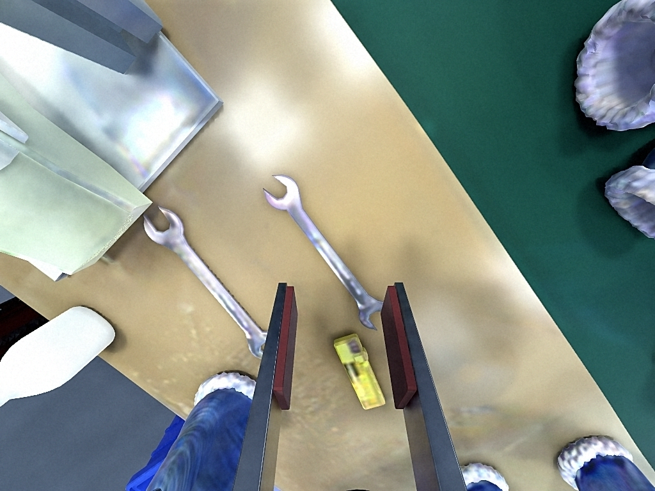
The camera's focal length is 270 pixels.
Operator: What's the extra depth of the steel wrench seen at (173, 233) beyond the spot at pixel (180, 71)?
[1] 10 cm
[2] 5 cm
Robot: 2
Operator: What's the extra depth of the spot at pixel (550, 302) beyond the spot at pixel (232, 22)?
[1] 12 cm
[2] 7 cm
[3] 32 cm
[4] 20 cm
Robot: 2
Operator: What's the extra depth of the yellow utility knife seen at (358, 378) beyond the spot at pixel (165, 92)?
[1] 5 cm
[2] 8 cm
Robot: 2
Operator: What's the extra depth of the spot at pixel (586, 297) beyond the small white glue bottle seen at (29, 366)? A rough figure will do.
Robot: 5 cm
Operator: which one closer to camera, the spot at pixel (194, 479) or the spot at pixel (618, 440)?
[1] the spot at pixel (618, 440)
[2] the spot at pixel (194, 479)
Robot: 2
Operator: Judging from the image, how far is the yellow utility knife seen at (358, 378) from the spot at pixel (232, 22)?
[1] 31 cm
[2] 18 cm
Robot: 1
Operator: How far from the small white glue bottle seen at (29, 366) is the steel wrench seen at (173, 233)?
[1] 26 cm
[2] 8 cm
[3] 14 cm
Robot: 3
